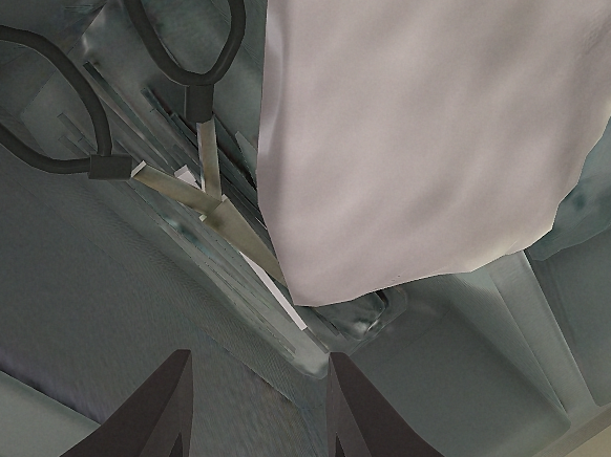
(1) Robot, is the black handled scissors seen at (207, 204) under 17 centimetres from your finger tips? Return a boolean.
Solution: true
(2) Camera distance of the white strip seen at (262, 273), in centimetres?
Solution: 23.2
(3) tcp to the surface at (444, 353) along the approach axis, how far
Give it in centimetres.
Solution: 13.6
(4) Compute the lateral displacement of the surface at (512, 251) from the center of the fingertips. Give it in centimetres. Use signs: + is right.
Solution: 7.0
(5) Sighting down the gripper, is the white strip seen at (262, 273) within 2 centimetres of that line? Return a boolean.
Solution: false
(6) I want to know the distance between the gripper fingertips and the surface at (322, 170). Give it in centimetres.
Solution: 4.2
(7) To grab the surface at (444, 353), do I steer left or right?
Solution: right
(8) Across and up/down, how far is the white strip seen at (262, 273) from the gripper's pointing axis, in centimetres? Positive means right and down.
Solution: -0.1, 4.7
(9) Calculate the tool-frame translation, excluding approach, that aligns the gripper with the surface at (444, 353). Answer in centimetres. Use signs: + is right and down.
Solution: 8.6, 10.8
